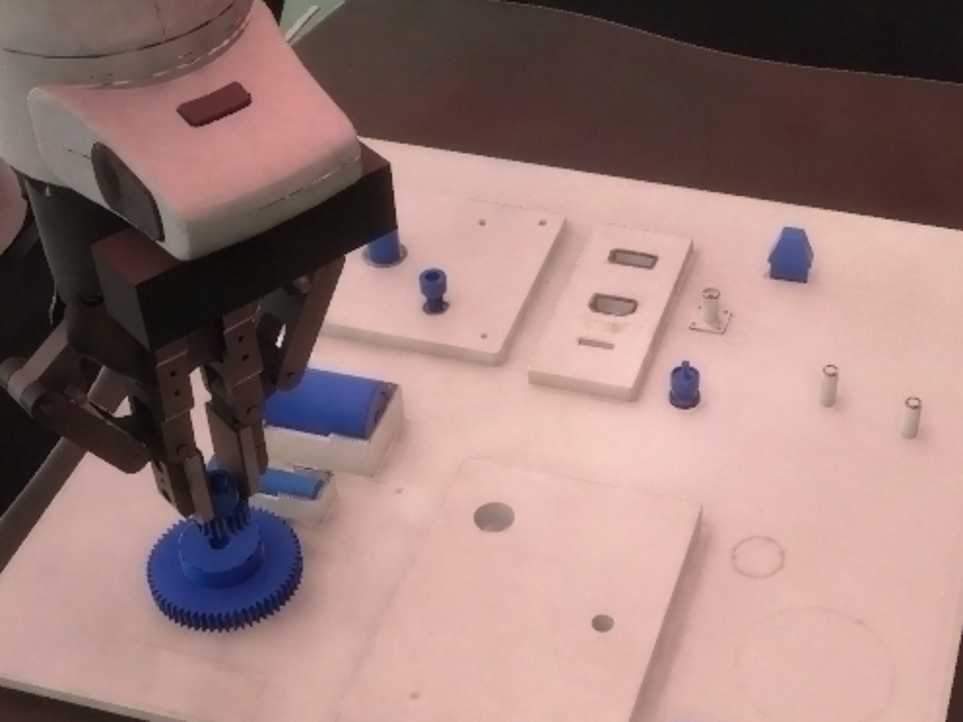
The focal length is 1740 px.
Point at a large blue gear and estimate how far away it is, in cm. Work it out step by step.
Position in the image: (257, 577)
Endpoints: (149, 585), (302, 557)
Size in pixels = sqrt((302 - 149)^2 + (585 - 557)^2) = 156 px
Actual size ≈ 6.1 cm
Distance from the camera = focal length * actual size / size in pixels = 1740 * 6.1 / 156 = 68.0 cm
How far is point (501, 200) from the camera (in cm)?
89.6
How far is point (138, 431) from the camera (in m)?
0.625
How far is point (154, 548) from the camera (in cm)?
71.5
